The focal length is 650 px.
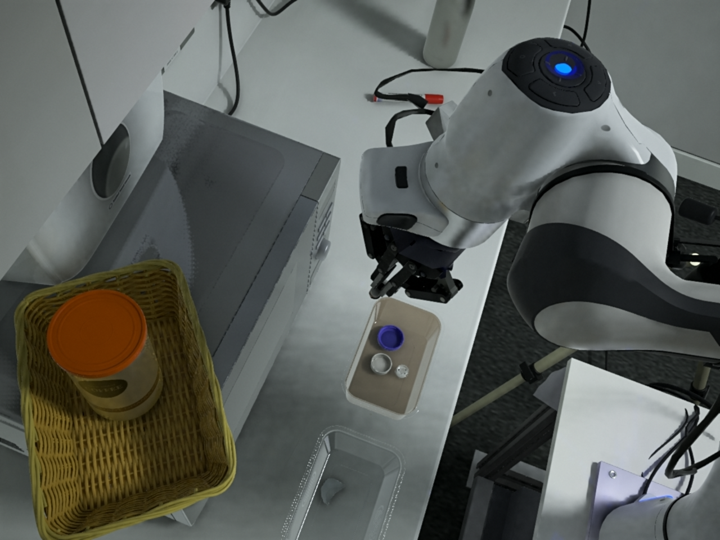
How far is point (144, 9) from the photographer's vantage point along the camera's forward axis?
0.298 meters

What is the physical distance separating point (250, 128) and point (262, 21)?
0.570 m

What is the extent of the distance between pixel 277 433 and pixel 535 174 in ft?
1.893

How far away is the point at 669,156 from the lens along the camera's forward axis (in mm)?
472

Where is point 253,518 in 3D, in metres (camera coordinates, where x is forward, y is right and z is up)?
(0.838, -0.136, -0.319)

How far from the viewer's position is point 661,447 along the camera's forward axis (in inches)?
45.33

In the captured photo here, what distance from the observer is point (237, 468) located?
86.6cm

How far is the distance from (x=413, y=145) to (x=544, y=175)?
125 millimetres

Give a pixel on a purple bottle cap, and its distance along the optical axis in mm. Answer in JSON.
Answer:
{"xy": [386, 335], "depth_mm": 987}

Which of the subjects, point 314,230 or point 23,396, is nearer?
point 23,396

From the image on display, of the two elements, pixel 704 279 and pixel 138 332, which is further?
pixel 704 279

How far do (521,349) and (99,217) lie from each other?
62.69 inches

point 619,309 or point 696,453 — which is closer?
point 619,309

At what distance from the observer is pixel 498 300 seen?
2.097 metres

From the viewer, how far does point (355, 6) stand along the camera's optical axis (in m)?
1.357

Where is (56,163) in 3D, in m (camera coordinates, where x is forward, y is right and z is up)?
(0.275, -0.128, 0.045)

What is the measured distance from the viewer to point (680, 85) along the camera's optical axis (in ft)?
7.190

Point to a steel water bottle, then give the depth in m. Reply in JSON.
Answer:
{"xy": [447, 49], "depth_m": 1.248}

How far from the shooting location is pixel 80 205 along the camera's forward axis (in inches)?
23.69
